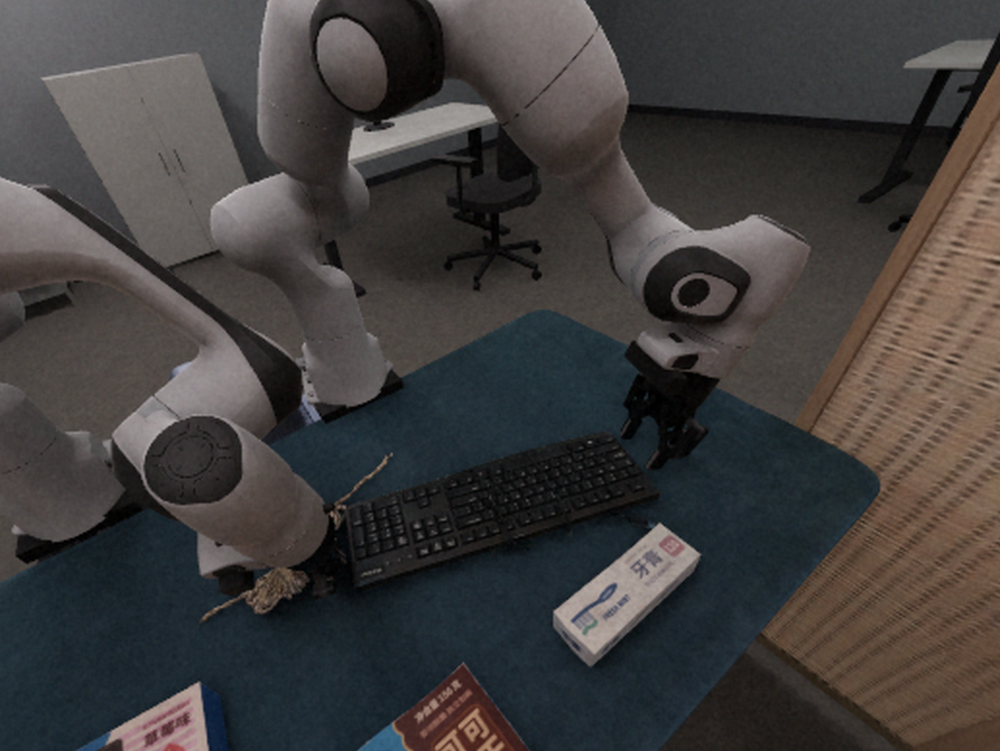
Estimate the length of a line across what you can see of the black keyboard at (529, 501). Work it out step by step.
True span: about 44.3 cm
Opposite edges: (348, 540), (647, 476)
Apparent span = sqrt((647 - 348)^2 + (540 - 476)^2) = 306 px
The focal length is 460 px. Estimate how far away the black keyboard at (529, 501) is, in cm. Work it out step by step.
Distance = focal length * true span / apparent span = 460 * 44.3 / 306 = 66.6 cm
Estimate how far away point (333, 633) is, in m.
0.573
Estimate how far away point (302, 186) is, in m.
0.650
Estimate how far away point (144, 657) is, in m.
0.579
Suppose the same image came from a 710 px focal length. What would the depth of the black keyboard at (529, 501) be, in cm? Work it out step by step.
Distance = focal length * true span / apparent span = 710 * 44.3 / 306 = 102.8 cm
